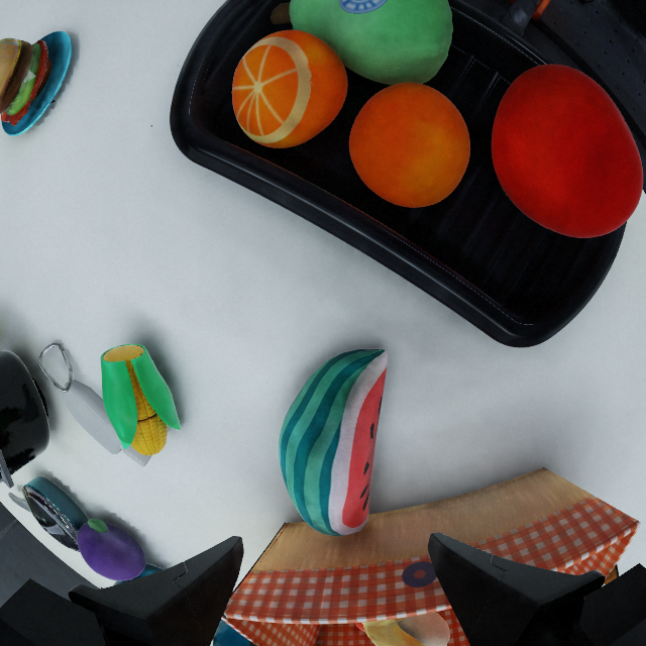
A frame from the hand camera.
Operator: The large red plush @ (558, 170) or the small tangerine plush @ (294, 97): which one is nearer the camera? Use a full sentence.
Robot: When the large red plush @ (558, 170) and the small tangerine plush @ (294, 97) are compared by distance to the camera, the closer is the large red plush.
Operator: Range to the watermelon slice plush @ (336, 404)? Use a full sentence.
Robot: From where the picture was taken, the watermelon slice plush @ (336, 404) is about 146 millimetres away.
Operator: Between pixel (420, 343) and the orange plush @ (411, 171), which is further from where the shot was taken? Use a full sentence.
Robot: Of the orange plush @ (411, 171) and pixel (420, 343), the one farther from the camera is pixel (420, 343).
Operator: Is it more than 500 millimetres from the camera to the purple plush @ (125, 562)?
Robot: no
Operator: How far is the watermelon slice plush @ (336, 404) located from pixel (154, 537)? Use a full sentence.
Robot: The Euclidean distance from the watermelon slice plush @ (336, 404) to pixel (154, 537) measures 288 millimetres.
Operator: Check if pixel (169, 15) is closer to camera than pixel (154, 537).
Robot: yes
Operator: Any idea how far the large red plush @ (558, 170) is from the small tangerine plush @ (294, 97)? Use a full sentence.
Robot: The distance of the large red plush @ (558, 170) from the small tangerine plush @ (294, 97) is about 103 millimetres.
